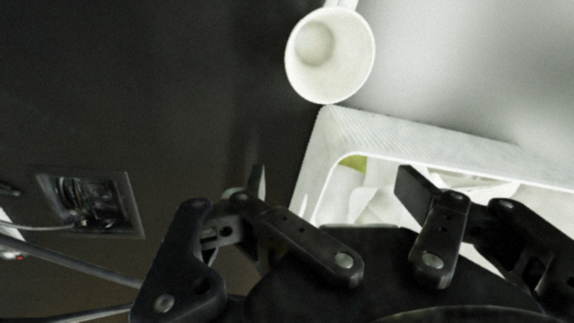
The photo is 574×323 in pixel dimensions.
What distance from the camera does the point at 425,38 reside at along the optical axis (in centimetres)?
31.8

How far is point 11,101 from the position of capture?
33.7cm

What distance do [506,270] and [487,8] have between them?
34.3cm

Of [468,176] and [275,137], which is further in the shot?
[468,176]

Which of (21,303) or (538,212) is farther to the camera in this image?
(21,303)

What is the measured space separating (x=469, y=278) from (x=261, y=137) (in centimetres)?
33.1

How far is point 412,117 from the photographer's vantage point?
1.234 feet

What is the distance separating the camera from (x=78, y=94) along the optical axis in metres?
0.336

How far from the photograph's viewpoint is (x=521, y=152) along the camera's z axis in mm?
357

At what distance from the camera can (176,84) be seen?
0.334 m

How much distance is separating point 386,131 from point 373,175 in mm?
56

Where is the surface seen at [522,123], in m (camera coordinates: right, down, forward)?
(0.372, -0.060, 0.391)

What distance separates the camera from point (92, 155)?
0.387 metres

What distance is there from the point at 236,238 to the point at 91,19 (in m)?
0.338

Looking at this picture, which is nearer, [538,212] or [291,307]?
[291,307]

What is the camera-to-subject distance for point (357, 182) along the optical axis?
0.325 metres

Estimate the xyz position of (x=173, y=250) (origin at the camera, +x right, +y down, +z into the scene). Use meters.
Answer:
(-0.038, 0.029, 0.082)

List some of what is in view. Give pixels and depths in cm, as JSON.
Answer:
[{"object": "white mug", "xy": [343, 63], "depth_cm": 28.4}]
